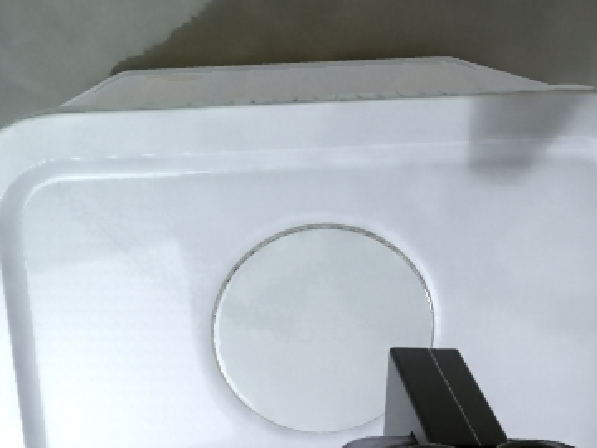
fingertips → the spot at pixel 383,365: 2 inches
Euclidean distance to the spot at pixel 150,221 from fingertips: 3 inches
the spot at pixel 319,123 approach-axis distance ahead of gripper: 2 inches
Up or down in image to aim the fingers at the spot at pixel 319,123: up
